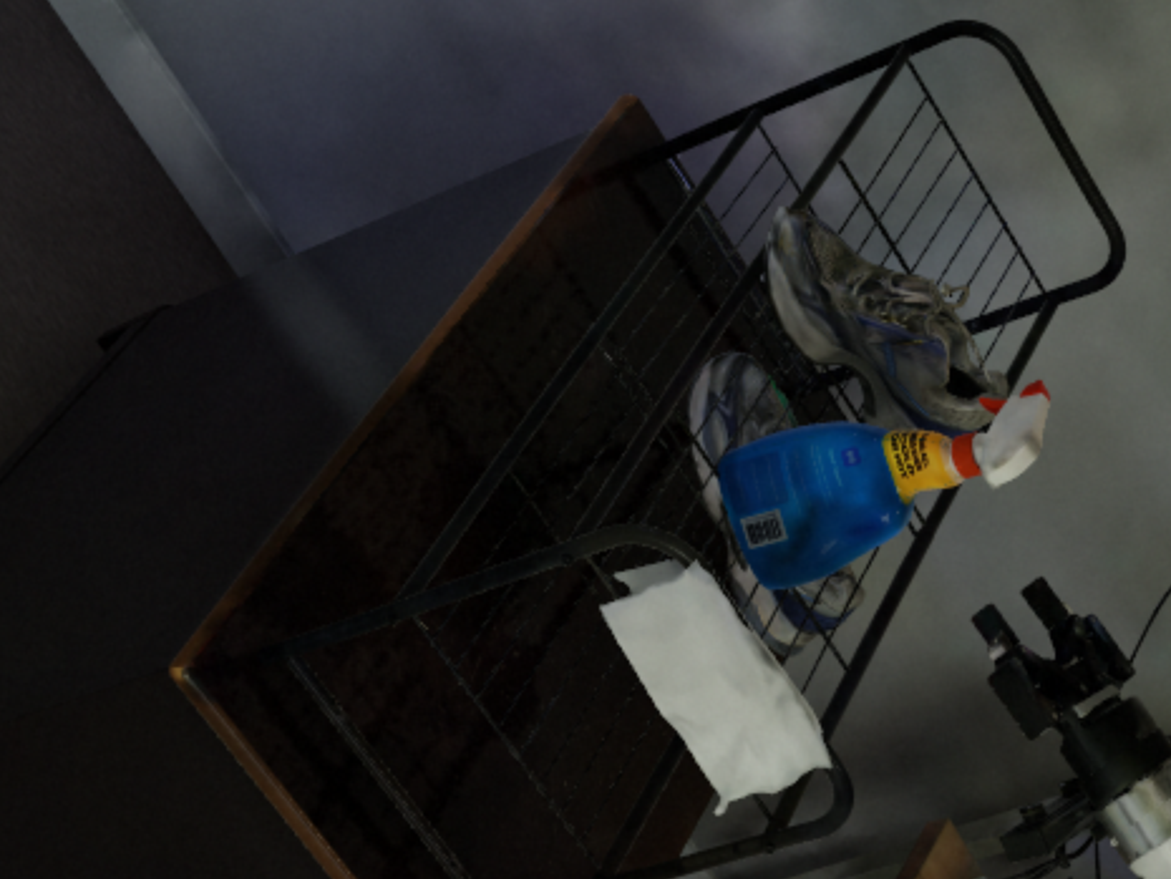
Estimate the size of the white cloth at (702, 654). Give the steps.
True size ≈ 19.1 cm
Edges: (652, 564), (779, 790)
Size in pixels = √((779 - 652)² + (790 - 564)²) = 259 px
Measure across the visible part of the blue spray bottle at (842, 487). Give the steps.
True size ≈ 10.7 cm
Edges: (817, 423), (868, 551)
Size in pixels = √((868 - 817)² + (551 - 423)²) = 138 px
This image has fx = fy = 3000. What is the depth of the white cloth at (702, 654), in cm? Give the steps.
Depth = focal length × true size / size in pixels = 3000 × 19.1 / 259 = 221.2 cm
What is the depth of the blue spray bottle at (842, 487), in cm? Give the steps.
Depth = focal length × true size / size in pixels = 3000 × 10.7 / 138 = 232.6 cm
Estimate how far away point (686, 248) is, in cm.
295.8
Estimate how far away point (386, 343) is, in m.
2.734
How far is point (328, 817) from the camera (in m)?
2.358
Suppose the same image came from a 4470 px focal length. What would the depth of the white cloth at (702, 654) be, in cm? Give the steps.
Depth = focal length × true size / size in pixels = 4470 × 19.1 / 259 = 329.6 cm
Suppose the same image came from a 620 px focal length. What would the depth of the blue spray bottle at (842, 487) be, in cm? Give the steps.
Depth = focal length × true size / size in pixels = 620 × 10.7 / 138 = 48.1 cm
